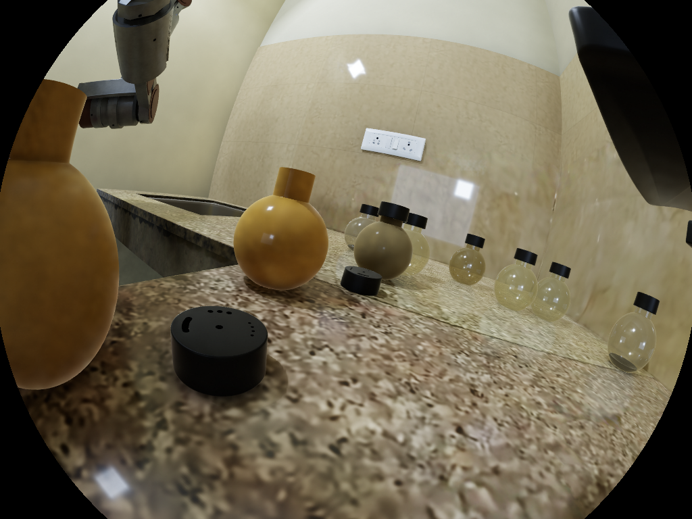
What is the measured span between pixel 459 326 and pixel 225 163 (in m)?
1.205

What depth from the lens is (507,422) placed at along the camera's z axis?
3.26 inches

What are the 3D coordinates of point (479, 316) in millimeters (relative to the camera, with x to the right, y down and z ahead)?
(161, 69, 257)

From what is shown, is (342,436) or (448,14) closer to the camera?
(342,436)

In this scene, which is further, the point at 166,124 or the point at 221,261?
the point at 166,124

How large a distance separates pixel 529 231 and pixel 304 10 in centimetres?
154.7

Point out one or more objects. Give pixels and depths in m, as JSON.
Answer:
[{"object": "orange spice jar", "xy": [273, 244], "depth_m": 0.162}, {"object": "beige spice jar", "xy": [372, 249], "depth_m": 0.296}]

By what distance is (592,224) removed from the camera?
384 millimetres

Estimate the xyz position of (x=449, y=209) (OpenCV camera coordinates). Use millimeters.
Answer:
(341, -167, 744)

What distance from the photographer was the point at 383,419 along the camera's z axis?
83 mm

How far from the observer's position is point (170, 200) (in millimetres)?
743

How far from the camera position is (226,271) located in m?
0.198

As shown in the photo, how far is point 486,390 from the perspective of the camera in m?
0.111

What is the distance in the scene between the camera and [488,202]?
69.6 centimetres

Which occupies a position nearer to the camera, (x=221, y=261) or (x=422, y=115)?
(x=221, y=261)

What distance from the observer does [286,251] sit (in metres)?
0.165

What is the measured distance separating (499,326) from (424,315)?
0.339ft

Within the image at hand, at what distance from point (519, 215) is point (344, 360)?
0.823 metres
